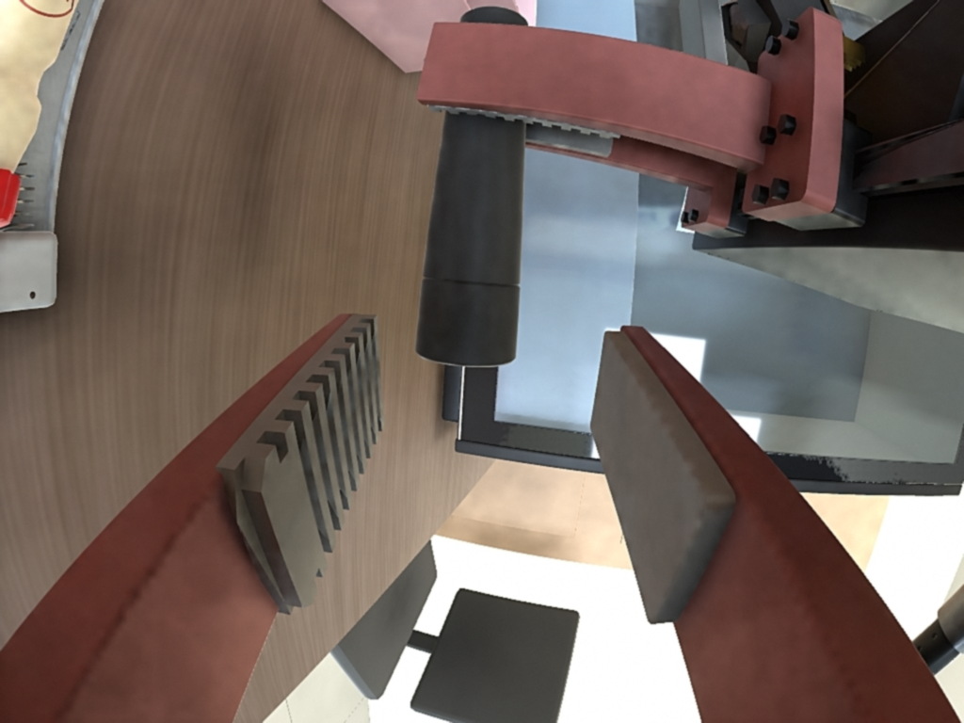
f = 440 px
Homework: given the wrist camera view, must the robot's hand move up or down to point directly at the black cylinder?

up

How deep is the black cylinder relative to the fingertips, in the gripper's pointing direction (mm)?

about 28 mm

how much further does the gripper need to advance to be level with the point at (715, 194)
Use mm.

about 43 mm

